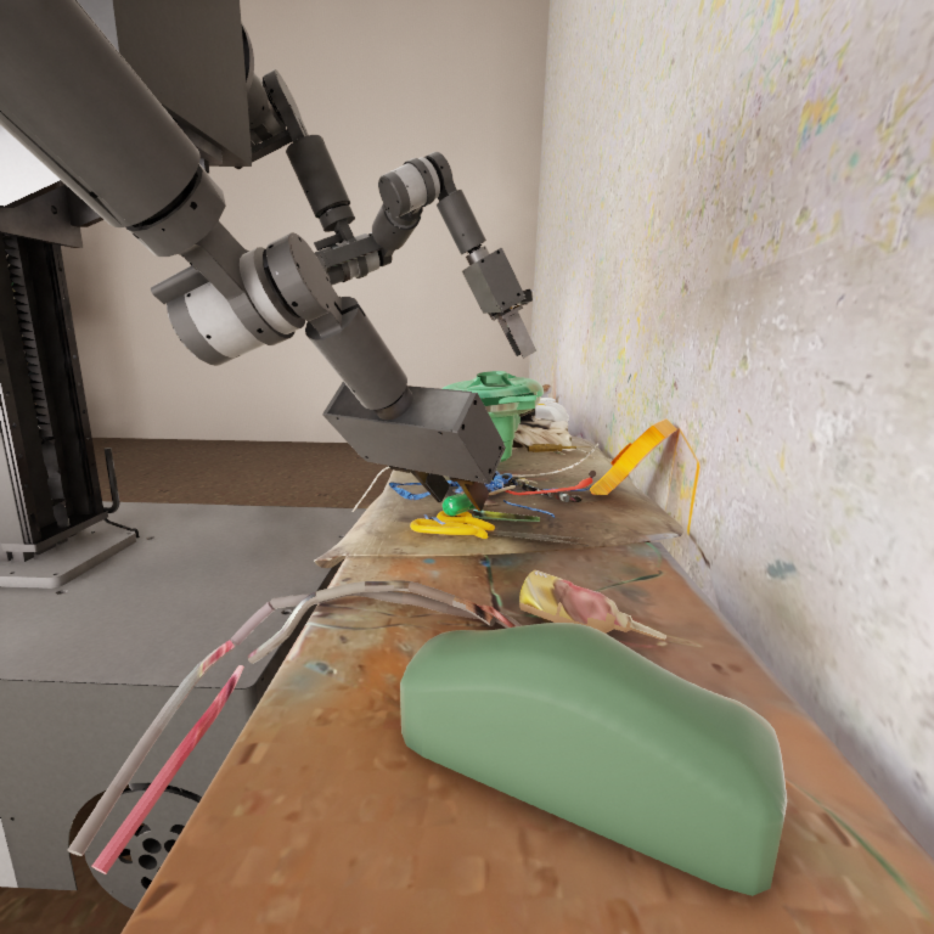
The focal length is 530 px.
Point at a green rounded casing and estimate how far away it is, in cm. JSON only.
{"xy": [592, 709], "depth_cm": 22.2}
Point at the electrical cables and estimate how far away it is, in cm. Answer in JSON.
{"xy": [197, 671], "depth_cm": 37.4}
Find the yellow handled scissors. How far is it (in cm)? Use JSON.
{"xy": [476, 524], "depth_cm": 58.5}
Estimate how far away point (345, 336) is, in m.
0.395
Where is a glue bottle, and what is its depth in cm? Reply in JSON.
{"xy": [553, 606], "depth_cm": 39.0}
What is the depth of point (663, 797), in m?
0.213
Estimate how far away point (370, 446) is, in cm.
53.7
